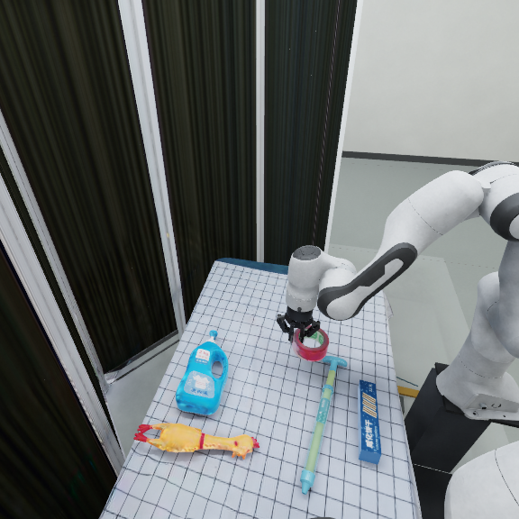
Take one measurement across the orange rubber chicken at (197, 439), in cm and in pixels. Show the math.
Physical span: about 33.9 cm
Edges: (135, 433), (259, 446)
Apparent span = sqrt((259 - 135)^2 + (446 - 433)^2) = 125 px
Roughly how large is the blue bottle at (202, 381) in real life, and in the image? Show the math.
Physical span: about 22.3 cm
Edges: (193, 412), (215, 344)
Apparent span = sqrt((215 - 193)^2 + (412 - 344)^2) = 71 px
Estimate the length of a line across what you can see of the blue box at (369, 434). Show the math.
Physical span: about 21.3 cm
Edges: (368, 382), (370, 463)
Apparent span = sqrt((370 - 368)^2 + (463 - 382)^2) = 81 px
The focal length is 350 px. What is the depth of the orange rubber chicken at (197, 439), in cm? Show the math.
Depth = focal length * physical span / apparent span = 350 * 33.9 / 125 = 94.9 cm
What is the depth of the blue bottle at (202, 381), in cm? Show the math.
Depth = focal length * physical span / apparent span = 350 * 22.3 / 71 = 109.9 cm
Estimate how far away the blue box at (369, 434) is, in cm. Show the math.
Depth = focal length * physical span / apparent span = 350 * 21.3 / 81 = 92.0 cm
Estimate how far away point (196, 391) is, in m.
1.02
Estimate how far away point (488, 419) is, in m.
0.99
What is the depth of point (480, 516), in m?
0.32
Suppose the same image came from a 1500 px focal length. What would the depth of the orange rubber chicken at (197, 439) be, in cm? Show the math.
Depth = focal length * physical span / apparent span = 1500 * 33.9 / 125 = 406.8 cm
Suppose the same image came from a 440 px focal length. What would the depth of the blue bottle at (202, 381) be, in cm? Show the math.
Depth = focal length * physical span / apparent span = 440 * 22.3 / 71 = 138.2 cm
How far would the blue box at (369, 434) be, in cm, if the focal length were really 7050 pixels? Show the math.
Depth = focal length * physical span / apparent span = 7050 * 21.3 / 81 = 1853.9 cm
